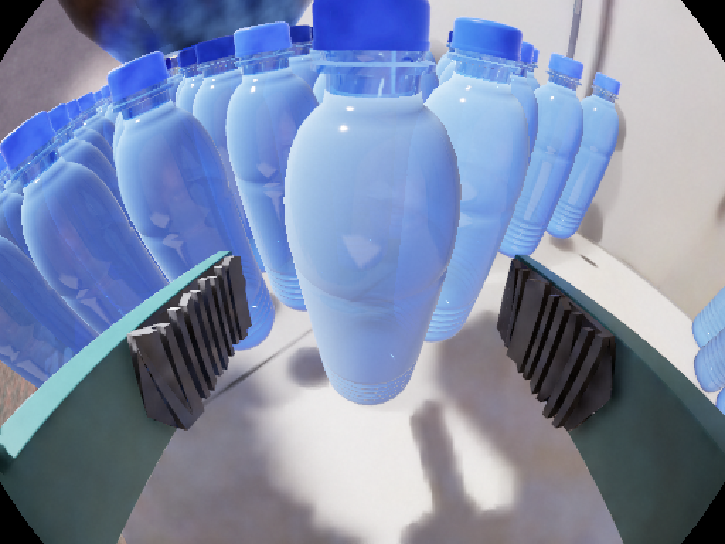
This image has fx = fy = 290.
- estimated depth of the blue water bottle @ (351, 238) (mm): 69
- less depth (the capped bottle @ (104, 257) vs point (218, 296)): point (218, 296)
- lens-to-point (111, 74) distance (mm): 64
